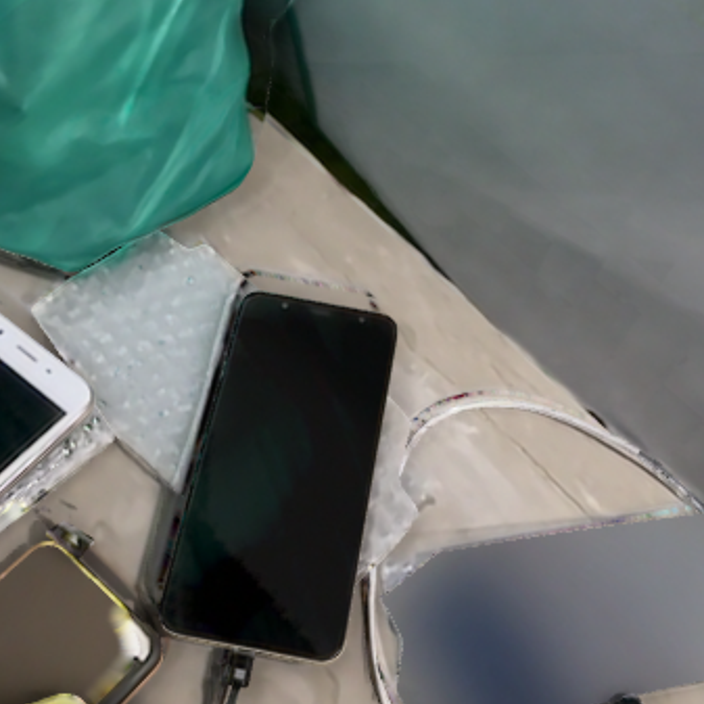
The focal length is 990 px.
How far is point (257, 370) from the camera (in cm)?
44.0
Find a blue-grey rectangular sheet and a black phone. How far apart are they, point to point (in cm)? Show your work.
Blue-grey rectangular sheet: at (650, 613), depth ≈ 41.6 cm
Black phone: at (297, 389), depth ≈ 43.7 cm
Gap in the image plane ≈ 17.6 cm
Depth gap = 43.7 - 41.6 = 2.1 cm
Straight-line distance = sqrt(gap in the image plane^2 + depth gap^2) = sqrt(17.6^2 + 2.1^2) = 17.7 cm
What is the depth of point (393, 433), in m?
0.44
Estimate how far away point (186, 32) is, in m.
0.44
